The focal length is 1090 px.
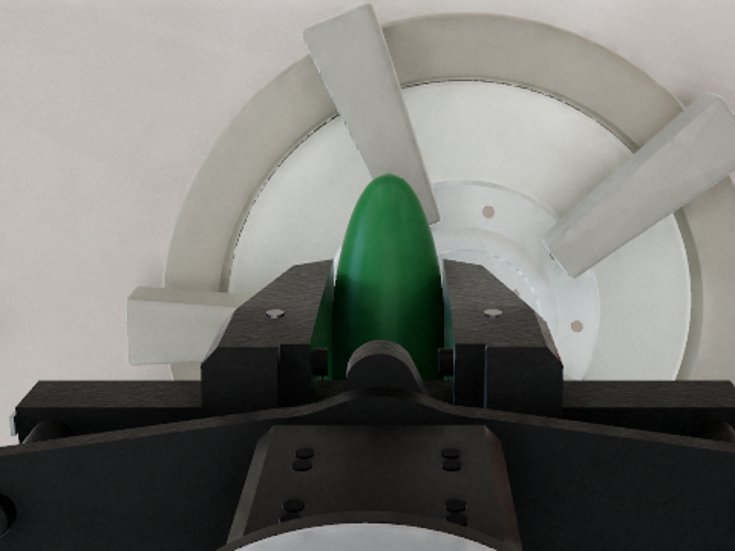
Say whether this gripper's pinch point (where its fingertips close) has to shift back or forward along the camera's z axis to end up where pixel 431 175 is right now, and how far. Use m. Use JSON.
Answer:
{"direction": "forward", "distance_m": 0.035}

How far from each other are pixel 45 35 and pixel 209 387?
4.57 inches

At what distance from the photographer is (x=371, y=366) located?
0.131 m

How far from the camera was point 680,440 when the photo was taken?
131mm

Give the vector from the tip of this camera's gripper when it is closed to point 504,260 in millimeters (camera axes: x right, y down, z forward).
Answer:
(25, -12, 32)

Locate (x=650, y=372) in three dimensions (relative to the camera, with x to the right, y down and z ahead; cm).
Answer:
(6.4, 2.2, 24.4)

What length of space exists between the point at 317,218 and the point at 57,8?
69 millimetres

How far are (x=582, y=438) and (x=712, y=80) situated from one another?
0.126 metres

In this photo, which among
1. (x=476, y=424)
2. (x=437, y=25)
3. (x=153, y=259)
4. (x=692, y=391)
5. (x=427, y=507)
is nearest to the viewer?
(x=427, y=507)

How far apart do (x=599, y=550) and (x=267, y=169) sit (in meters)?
0.121

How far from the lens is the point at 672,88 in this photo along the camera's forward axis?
9.02 inches

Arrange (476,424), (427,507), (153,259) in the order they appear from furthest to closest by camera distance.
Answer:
(153,259), (476,424), (427,507)

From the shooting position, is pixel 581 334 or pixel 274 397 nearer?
pixel 274 397

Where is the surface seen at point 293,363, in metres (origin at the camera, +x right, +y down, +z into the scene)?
(-0.010, 0.012, 0.146)

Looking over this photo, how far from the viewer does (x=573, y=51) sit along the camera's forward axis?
0.726ft

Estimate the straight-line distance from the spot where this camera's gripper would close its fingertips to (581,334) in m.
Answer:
0.058

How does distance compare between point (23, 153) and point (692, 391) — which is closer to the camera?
point (692, 391)

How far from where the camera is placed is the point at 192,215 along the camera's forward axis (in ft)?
0.759

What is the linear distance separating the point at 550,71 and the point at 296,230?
63mm

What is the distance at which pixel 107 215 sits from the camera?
0.238m

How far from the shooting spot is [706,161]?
21.5cm

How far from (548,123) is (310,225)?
0.182 feet

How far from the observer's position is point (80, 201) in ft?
0.780

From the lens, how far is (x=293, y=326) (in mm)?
152

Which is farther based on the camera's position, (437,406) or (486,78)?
(486,78)

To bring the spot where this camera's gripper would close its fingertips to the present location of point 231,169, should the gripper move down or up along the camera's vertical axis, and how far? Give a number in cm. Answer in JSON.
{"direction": "up", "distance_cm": 3.1}

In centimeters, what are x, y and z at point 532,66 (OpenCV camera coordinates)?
(3.4, -4.3, 22.2)
